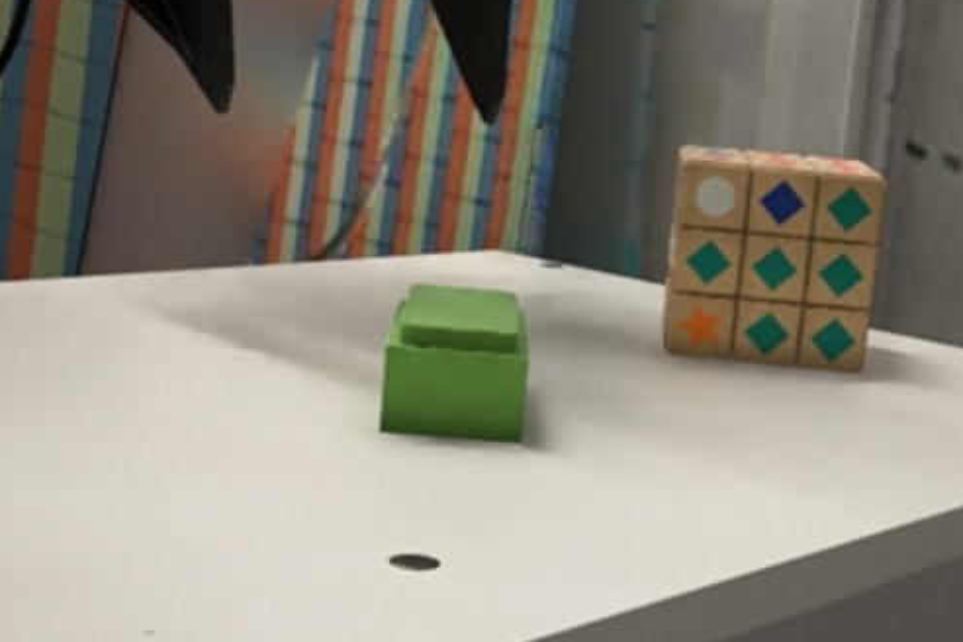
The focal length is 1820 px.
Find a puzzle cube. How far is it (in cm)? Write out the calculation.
Location: (805, 300)
Edge pixels: (763, 363), (784, 154)
Span in the image = √((784 − 763)² + (363 − 154)²) = 210 px
Physical span ≈ 6.3 cm
Distance from the camera = focal length × physical span / span in the image = 1820 × 6.3 / 210 = 54.6 cm
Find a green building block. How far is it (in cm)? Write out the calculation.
Location: (425, 392)
Edge pixels: (385, 357), (528, 368)
Span in the image = √((528 − 385)² + (368 − 357)²) = 143 px
Physical span ≈ 3.1 cm
Distance from the camera = focal length × physical span / span in the image = 1820 × 3.1 / 143 = 39.5 cm
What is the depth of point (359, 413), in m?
0.42
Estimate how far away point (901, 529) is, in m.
0.36
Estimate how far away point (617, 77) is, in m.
1.05
